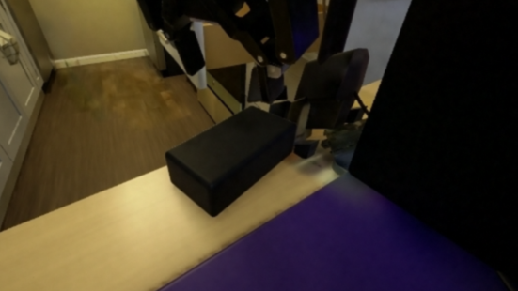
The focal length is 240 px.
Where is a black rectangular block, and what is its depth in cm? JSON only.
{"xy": [224, 150], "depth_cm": 25.4}
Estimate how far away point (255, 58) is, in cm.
16.1
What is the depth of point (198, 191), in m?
0.233
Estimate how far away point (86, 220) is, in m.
0.245
